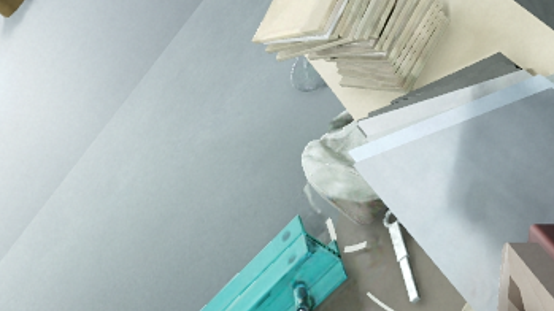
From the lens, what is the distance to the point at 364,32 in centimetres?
49.3

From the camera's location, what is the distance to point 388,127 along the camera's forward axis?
489 millimetres

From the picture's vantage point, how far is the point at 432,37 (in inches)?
20.37

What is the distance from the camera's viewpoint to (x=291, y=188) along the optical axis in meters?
1.760

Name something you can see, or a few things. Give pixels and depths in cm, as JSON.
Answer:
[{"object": "flat sheet", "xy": [429, 126], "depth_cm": 45.6}]

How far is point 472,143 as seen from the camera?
42.5 centimetres

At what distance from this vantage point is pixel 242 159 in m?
1.950

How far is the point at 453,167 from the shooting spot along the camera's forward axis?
1.397 ft

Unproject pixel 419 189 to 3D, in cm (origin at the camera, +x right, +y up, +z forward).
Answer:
(5.6, -1.3, 43.5)

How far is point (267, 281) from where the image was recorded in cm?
150.7

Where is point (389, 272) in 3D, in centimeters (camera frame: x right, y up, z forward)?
(14.7, -15.2, 143.8)
